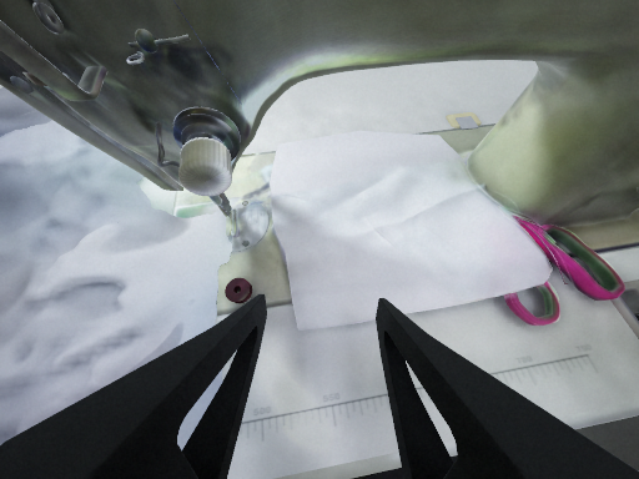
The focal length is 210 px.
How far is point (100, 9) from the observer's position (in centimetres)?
6.1

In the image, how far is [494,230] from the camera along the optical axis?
0.19 meters

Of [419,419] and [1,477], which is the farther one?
[419,419]

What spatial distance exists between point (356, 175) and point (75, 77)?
200 millimetres

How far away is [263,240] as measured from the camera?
21.0 cm

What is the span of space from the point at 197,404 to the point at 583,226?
379mm

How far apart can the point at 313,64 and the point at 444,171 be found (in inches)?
8.02

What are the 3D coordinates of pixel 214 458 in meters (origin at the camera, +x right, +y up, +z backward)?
(-0.034, -0.070, -0.068)

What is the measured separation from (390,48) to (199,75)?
0.07 meters

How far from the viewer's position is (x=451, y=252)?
0.637 feet

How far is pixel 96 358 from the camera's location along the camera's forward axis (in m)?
0.15

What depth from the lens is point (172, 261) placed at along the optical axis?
7.86 inches

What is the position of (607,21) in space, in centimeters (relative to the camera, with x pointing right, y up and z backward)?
(10.8, 8.2, -8.1)

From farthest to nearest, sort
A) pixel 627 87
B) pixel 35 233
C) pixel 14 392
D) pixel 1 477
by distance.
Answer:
pixel 35 233 → pixel 14 392 → pixel 627 87 → pixel 1 477

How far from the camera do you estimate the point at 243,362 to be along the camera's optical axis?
0.09 metres

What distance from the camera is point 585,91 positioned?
0.395 feet

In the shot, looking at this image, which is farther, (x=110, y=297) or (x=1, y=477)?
(x=110, y=297)
